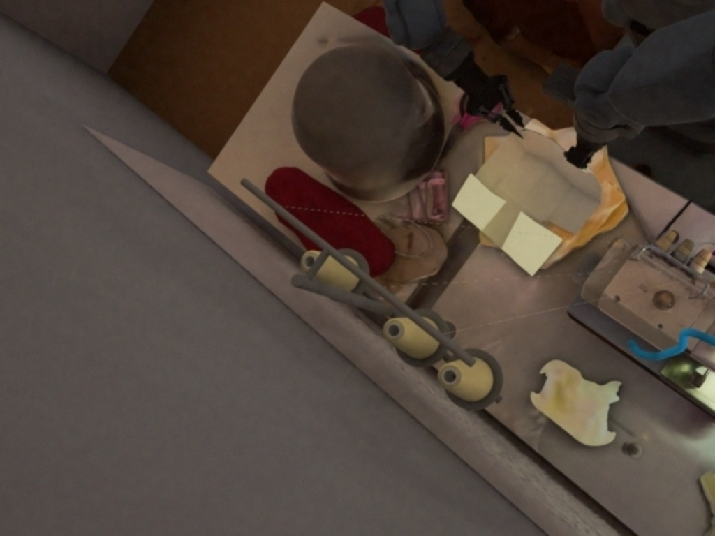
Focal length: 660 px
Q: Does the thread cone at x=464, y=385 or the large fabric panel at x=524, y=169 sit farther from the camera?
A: the large fabric panel
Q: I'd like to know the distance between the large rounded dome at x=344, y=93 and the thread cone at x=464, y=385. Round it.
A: 2 feet
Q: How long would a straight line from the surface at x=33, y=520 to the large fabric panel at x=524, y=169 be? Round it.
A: 4 feet
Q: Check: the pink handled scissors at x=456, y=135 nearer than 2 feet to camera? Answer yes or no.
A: no
